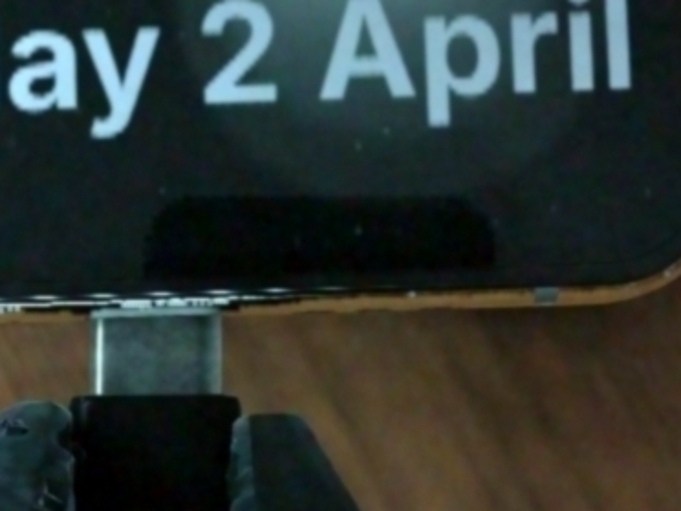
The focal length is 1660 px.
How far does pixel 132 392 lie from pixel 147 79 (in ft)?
0.064

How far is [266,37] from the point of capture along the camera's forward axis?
102mm

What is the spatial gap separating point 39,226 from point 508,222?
2.9 cm

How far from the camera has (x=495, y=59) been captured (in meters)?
0.102

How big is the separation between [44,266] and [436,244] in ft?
0.079

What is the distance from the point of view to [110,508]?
9.9cm

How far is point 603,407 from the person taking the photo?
0.547ft

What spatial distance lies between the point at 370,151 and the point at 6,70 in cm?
2.3

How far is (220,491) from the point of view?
100mm

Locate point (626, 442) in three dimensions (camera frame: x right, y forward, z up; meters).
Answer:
(0.028, 0.166, -0.018)

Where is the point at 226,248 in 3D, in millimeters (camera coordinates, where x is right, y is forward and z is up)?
(-7, 101, 0)

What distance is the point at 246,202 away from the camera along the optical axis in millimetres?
101

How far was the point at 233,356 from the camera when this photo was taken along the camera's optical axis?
0.166 meters

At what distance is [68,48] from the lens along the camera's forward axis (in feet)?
0.332

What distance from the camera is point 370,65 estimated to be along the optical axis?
0.102 metres

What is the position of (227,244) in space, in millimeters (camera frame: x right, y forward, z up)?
(-7, 101, 1)

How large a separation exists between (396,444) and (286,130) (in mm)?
70
